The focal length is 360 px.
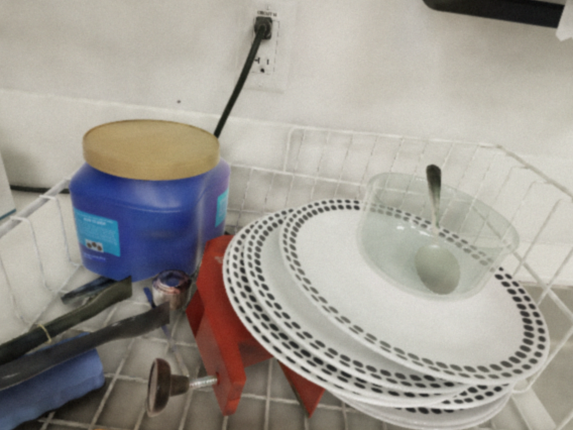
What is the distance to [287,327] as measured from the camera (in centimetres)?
28.3

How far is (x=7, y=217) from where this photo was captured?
50.1 cm

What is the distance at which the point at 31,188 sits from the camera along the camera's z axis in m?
0.558

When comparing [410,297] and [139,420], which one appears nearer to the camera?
[139,420]

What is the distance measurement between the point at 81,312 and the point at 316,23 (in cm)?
44.5

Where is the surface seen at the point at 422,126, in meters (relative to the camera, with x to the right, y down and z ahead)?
(0.209, -0.137, 0.553)

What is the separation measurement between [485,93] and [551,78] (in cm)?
9.1

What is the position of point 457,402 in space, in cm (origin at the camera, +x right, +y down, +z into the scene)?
(14.6, 16.0, 31.3)

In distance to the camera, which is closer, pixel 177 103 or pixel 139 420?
pixel 139 420

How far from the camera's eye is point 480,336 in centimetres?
32.2

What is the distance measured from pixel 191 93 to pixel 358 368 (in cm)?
42.8

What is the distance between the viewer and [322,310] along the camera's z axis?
27.9cm

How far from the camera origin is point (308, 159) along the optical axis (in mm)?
561

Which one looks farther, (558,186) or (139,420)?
(558,186)

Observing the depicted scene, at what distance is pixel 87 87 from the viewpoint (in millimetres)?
506

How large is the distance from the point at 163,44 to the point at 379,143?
0.343 m

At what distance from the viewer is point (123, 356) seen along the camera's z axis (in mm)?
340

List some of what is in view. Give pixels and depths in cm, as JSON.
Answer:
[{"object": "dinner plate", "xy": [391, 421], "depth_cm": 30.1}, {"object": "glass bowl", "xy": [450, 272], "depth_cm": 30.8}]
